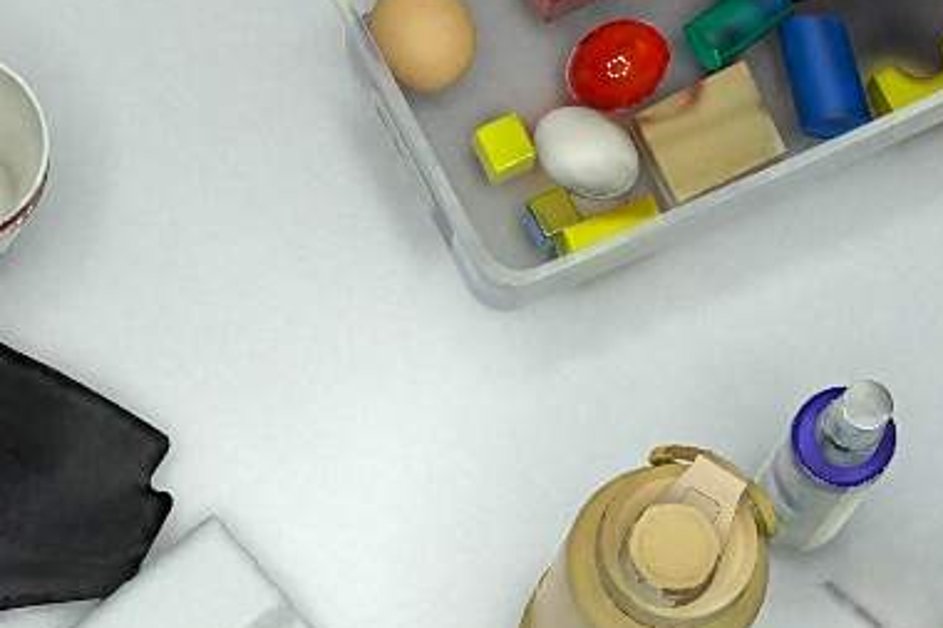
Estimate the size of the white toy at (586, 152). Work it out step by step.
Physical size ≈ 5.6 cm
Opposite edges: (541, 120), (632, 185)
Size in the image = √((632 - 541)² + (185 - 120)²) = 112 px
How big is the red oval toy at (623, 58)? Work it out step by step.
Physical size ≈ 5.3 cm
Opposite edges: (580, 102), (656, 27)
Size in the image = √((656 - 580)² + (102 - 27)²) = 107 px
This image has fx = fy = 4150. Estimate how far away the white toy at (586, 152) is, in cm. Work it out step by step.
Depth = focal length × physical size / size in the image = 4150 × 5.6 / 112 = 207.5 cm
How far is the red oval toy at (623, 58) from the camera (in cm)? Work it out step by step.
Depth = focal length × physical size / size in the image = 4150 × 5.3 / 107 = 205.6 cm
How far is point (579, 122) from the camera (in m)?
2.065
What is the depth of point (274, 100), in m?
2.087
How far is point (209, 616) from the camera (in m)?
1.979
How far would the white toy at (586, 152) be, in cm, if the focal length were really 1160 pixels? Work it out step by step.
Depth = focal length × physical size / size in the image = 1160 × 5.6 / 112 = 58.0 cm
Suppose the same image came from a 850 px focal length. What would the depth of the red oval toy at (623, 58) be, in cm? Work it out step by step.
Depth = focal length × physical size / size in the image = 850 × 5.3 / 107 = 42.1 cm
